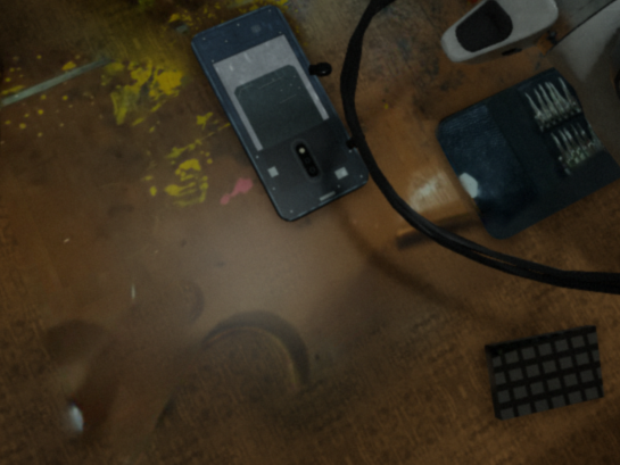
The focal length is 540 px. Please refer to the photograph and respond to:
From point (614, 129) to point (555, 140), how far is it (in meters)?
0.170

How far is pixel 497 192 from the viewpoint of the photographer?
0.435 meters

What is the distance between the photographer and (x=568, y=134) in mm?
445

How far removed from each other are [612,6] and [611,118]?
0.189 ft

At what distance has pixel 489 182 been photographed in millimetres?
436

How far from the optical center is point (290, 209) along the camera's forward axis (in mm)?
414

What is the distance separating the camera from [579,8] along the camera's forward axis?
0.867 feet

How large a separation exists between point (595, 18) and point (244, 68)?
10.13 inches

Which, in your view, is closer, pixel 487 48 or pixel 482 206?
pixel 487 48

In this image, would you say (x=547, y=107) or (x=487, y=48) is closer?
(x=487, y=48)

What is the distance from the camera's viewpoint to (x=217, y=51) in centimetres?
42.5

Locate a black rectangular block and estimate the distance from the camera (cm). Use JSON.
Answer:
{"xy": [544, 382], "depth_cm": 41.0}

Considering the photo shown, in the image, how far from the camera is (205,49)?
425 millimetres

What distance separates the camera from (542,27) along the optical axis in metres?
0.281

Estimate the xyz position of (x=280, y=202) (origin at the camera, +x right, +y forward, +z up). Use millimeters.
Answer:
(-22, 414, 23)

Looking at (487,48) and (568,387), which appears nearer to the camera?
(487,48)

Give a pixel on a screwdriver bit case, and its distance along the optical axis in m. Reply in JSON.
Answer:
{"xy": [519, 172], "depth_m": 0.440}

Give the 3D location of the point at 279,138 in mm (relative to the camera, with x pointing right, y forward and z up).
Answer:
(-24, 421, 75)

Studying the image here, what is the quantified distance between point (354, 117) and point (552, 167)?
26.1 cm
